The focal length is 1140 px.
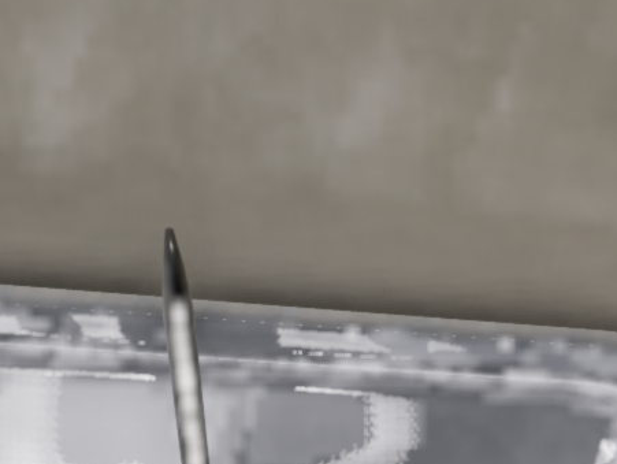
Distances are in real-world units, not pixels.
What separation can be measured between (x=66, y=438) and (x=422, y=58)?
6.8cm

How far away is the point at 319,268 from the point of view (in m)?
0.142

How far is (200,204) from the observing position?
0.444 feet

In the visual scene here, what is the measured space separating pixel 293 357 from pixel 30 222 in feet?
0.114

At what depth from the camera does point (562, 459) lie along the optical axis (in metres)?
0.161

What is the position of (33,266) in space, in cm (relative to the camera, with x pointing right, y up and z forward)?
(-3.3, -0.4, 13.8)

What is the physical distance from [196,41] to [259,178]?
1.9cm

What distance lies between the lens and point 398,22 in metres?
0.125

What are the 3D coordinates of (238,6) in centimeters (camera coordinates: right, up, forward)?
(-0.7, 2.4, 12.2)

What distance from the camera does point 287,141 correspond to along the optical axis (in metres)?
0.132

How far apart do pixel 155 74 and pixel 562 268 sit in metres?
0.058

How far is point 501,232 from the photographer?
0.142m

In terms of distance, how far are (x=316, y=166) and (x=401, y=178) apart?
0.034 ft

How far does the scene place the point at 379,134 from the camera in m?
0.133

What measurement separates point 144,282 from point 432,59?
0.044 m

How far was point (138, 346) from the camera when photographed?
0.128 meters

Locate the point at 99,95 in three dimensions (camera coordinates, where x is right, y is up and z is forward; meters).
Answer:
(-0.023, 0.015, 0.126)

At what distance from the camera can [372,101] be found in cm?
13.0
